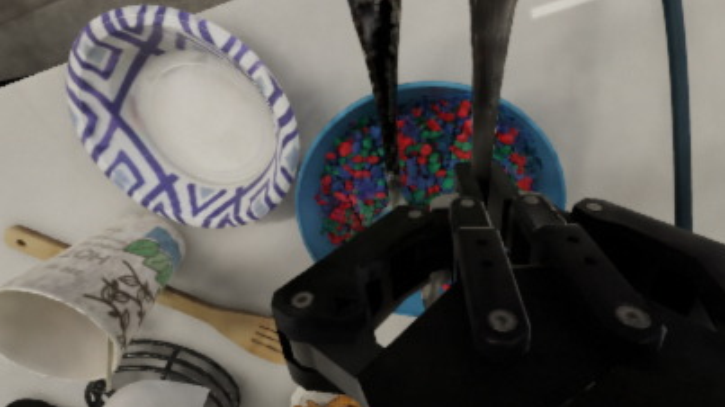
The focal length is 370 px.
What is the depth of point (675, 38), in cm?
19.9
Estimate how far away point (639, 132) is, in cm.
28.0
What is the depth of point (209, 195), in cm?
29.7
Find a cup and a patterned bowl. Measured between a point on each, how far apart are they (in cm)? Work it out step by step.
Cup: pixel (103, 294), depth ≈ 24.6 cm
Patterned bowl: pixel (126, 71), depth ≈ 25.2 cm
Difference across the image ≈ 15.0 cm
Depth difference = 25.2 − 24.6 = 0.6 cm
Straight-line distance = √(difference across the image² + depth difference²) = √(15.0² + 0.6²) = 15.0 cm
